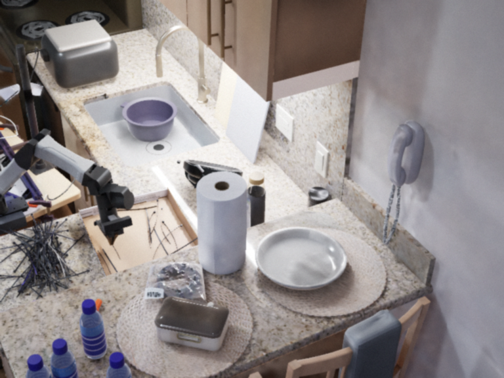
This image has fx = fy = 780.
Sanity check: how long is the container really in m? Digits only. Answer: 0.19
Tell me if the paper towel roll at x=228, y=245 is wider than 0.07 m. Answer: yes
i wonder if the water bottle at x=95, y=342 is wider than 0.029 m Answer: yes
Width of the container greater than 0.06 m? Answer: yes
